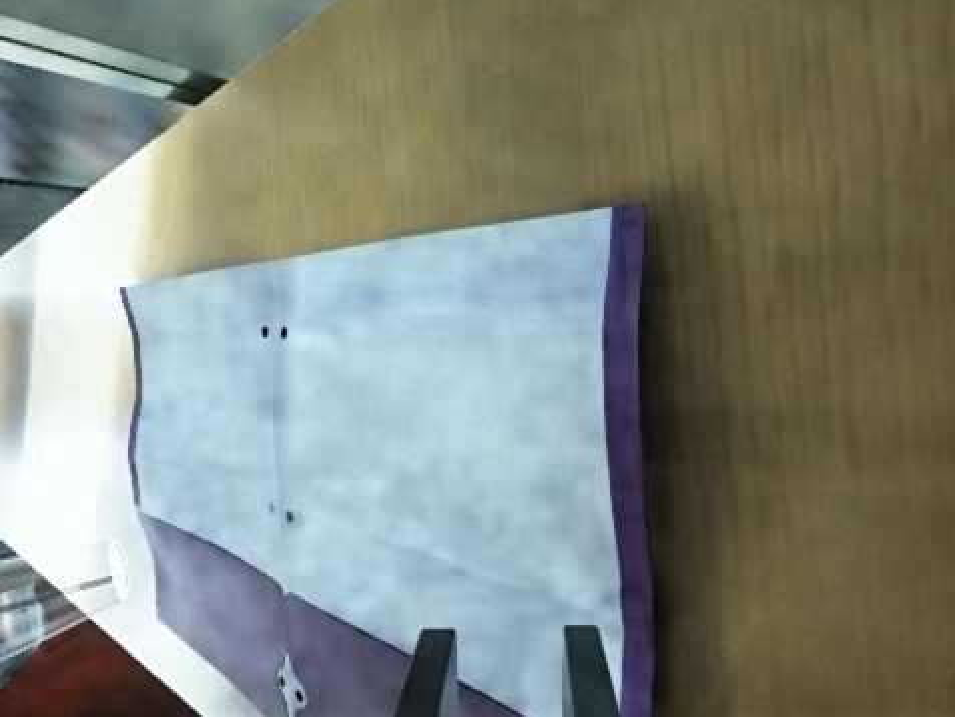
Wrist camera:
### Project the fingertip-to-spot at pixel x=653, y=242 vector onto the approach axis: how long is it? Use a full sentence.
In the gripper's forward direction, the gap from the tips to the spot at pixel x=653, y=242 measures 0.069m.

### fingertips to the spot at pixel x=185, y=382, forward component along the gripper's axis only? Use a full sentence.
Along where the gripper points, the separation between its tips and the spot at pixel x=185, y=382 is 0.301m.

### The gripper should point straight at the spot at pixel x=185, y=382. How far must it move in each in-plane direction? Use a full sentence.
The gripper is lined up with the spot at pixel x=185, y=382 once it moves 0.246m left and 0.025m up.

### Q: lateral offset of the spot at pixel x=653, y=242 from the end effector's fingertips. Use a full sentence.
In the left-right direction, the spot at pixel x=653, y=242 is displaced from the claw by 0.045m right.

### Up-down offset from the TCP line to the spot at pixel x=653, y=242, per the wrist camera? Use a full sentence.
The up/down offset of the spot at pixel x=653, y=242 from the tool axis, in the gripper frame, is 0.096m up.

